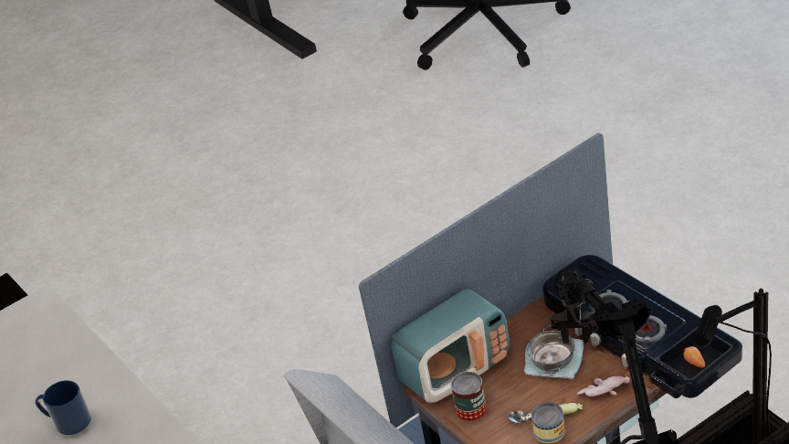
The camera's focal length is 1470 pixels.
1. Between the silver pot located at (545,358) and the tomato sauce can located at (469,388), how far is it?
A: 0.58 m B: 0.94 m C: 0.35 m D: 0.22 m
D
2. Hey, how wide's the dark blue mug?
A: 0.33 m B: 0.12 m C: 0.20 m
B
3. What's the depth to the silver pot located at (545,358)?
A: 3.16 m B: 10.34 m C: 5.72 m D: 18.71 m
A
